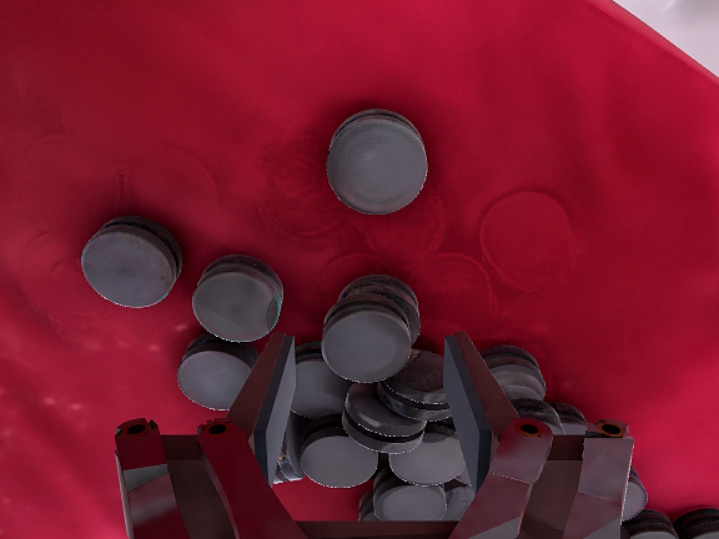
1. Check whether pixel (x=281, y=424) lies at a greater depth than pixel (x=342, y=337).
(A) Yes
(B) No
B
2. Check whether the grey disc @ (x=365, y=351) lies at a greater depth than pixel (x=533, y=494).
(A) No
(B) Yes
B
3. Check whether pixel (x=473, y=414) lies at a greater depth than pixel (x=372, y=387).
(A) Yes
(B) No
B
